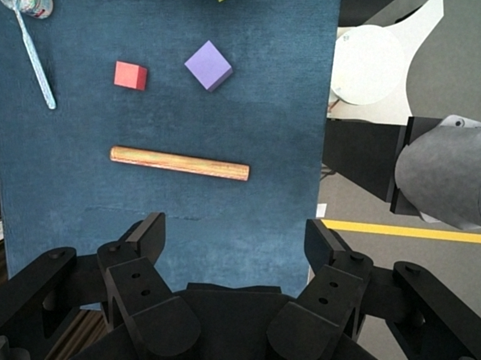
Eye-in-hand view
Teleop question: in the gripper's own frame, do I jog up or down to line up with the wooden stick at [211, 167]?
down

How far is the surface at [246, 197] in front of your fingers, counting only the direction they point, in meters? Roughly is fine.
approx. 0.30 meters

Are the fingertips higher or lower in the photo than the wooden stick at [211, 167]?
lower

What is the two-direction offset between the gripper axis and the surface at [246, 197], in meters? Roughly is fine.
0.02 meters right and 0.08 meters down

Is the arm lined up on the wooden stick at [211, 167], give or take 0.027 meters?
no

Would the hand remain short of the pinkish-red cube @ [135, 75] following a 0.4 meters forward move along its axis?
no

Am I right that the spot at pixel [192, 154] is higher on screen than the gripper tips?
yes

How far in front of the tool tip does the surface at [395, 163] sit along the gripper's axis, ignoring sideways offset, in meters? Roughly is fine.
approx. 0.30 meters

